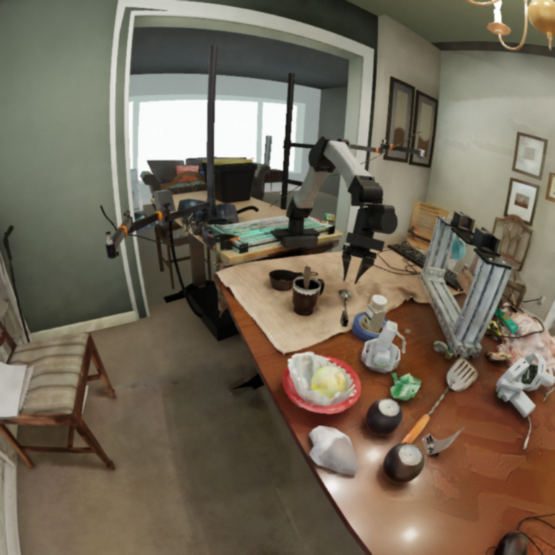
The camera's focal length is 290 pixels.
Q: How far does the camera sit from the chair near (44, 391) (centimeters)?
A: around 74.3 centimeters
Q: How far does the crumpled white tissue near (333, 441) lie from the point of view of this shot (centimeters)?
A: around 39.8 centimeters
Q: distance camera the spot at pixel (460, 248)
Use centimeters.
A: around 78.5 centimeters
